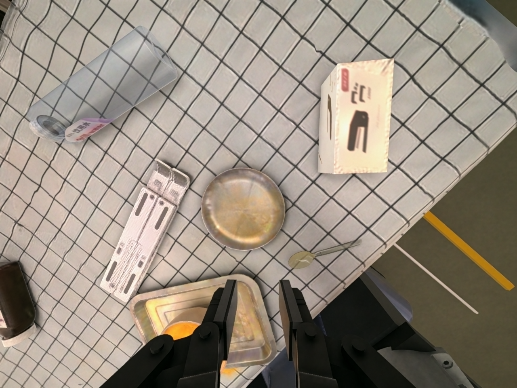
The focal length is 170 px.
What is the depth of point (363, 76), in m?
0.190
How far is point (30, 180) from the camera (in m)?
0.317
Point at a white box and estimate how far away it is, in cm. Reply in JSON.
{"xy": [364, 141], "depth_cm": 19.9}
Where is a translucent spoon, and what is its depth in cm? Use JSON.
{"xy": [301, 258], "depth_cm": 28.8}
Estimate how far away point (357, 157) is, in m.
0.202
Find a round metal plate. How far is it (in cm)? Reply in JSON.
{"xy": [251, 200], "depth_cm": 28.0}
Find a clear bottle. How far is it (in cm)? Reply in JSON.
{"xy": [139, 71], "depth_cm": 21.4}
